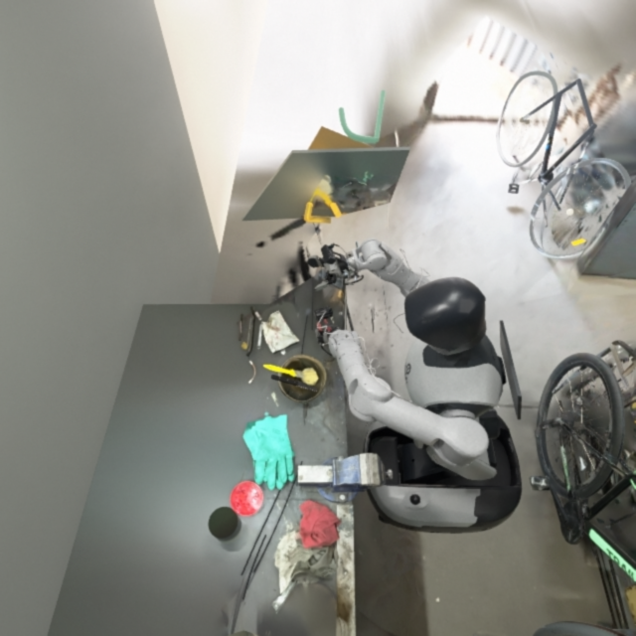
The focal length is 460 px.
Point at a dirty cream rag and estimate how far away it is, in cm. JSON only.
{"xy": [294, 562], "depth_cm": 139.2}
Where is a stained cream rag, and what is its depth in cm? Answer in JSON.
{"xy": [280, 334], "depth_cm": 185.6}
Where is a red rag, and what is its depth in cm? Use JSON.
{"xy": [313, 522], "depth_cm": 147.2}
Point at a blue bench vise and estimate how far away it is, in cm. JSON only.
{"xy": [343, 478], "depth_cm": 146.5}
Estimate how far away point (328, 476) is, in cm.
149.4
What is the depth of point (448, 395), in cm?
132.9
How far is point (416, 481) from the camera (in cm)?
228.5
